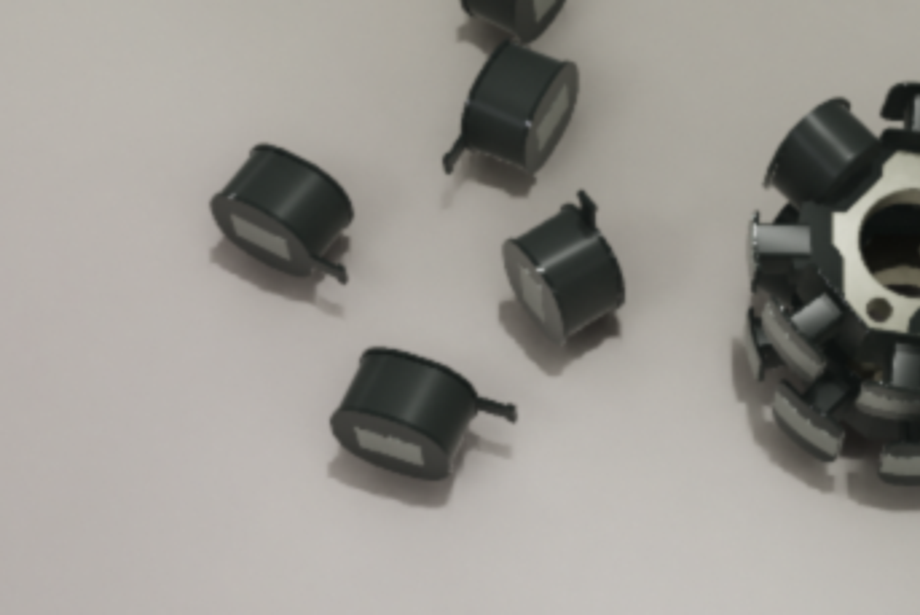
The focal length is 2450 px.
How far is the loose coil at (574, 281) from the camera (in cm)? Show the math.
True span ~ 3.0 cm
Endpoints: (539, 223), (597, 318)
Span in the image = sqrt((597 - 539)**2 + (318 - 223)**2) = 111 px
Depth = focal length * true span / span in the image = 2450 * 3.0 / 111 = 66.2 cm
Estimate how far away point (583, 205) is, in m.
0.639
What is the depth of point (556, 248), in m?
0.641
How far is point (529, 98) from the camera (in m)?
0.676
